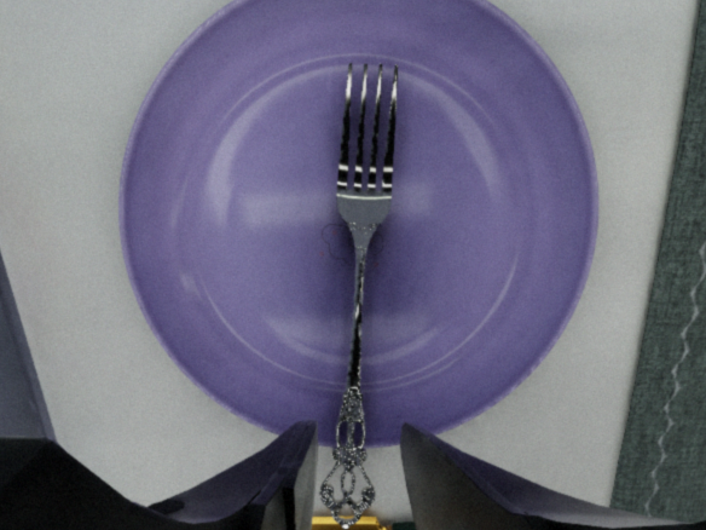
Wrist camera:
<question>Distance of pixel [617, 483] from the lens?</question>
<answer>~18.5 centimetres.</answer>
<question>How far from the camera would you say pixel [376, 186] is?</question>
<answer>~15.0 centimetres.</answer>
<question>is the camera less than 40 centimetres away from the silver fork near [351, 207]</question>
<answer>Yes.</answer>
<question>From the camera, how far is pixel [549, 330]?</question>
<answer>~14.1 centimetres.</answer>
